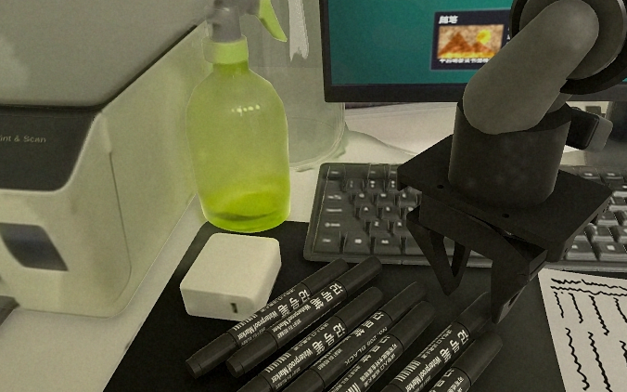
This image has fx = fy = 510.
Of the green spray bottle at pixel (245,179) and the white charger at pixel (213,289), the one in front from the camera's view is the white charger.
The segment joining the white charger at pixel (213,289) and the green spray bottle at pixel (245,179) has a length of 95mm.
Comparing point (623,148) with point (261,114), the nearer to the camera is point (261,114).
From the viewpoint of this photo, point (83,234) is 327mm away.
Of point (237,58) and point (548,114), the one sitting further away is point (237,58).
